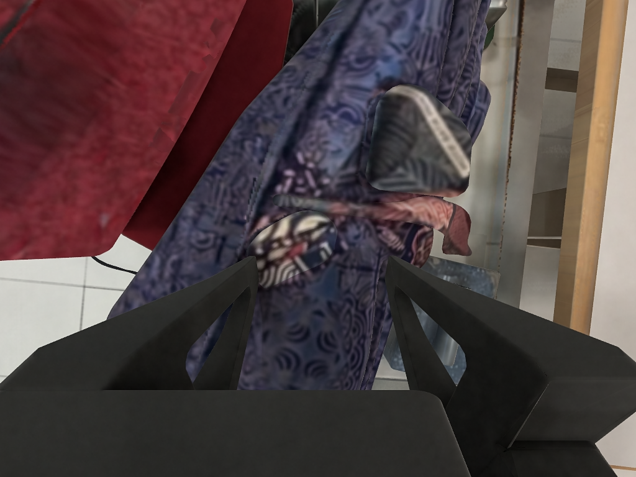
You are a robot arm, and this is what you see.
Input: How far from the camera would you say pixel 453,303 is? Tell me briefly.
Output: The distance between the lens and pixel 453,303 is 2.5 inches.
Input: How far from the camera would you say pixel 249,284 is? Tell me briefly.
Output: The distance between the lens and pixel 249,284 is 4.1 inches.
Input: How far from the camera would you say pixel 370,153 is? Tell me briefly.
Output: The distance between the lens and pixel 370,153 is 4.5 inches.
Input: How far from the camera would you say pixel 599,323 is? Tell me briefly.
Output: The distance between the lens and pixel 599,323 is 8.9 inches.
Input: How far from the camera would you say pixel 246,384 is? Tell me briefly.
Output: The distance between the lens and pixel 246,384 is 4.7 inches.
